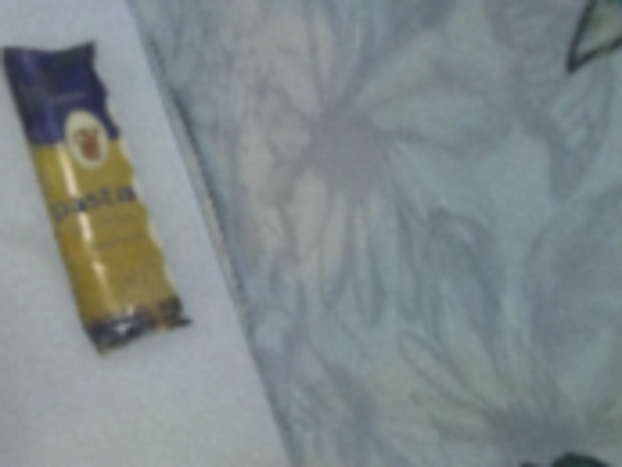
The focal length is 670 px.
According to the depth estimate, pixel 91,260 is 22 in from the camera.
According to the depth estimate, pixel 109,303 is 22 in from the camera.
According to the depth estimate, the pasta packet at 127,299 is 22 in from the camera.
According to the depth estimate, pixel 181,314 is 23 in from the camera.
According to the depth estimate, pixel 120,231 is 23 in from the camera.
